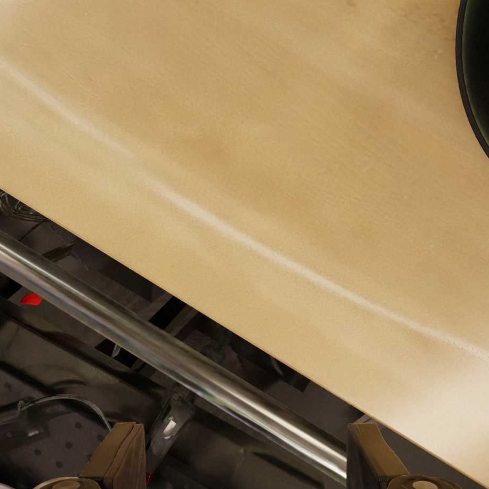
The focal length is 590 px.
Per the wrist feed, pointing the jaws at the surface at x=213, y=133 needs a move up.
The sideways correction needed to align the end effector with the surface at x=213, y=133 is 0.02 m to the left.
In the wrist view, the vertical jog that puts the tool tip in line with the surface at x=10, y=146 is 0.11 m up.
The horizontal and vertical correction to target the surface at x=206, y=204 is 0.02 m to the left and 0.07 m up.
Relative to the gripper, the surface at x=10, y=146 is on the left.
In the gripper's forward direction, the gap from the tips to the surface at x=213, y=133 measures 0.18 m.
